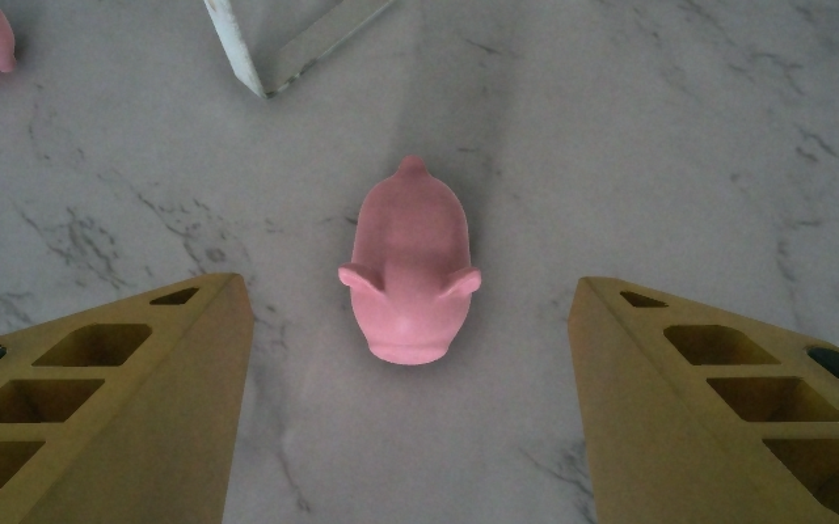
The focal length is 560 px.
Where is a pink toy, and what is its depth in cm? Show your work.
Pixel: (401, 228)
Endpoints: (373, 353), (447, 186)
Apparent span = √((447 − 373)² + (353 − 186)²) = 183 px
Real span ≈ 4.5 cm
Depth = focal length × real span ÷ apparent span = 560 × 4.5 ÷ 183 = 13.8 cm
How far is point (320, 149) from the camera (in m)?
0.171
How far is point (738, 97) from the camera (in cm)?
17.9
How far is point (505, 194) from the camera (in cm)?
16.6
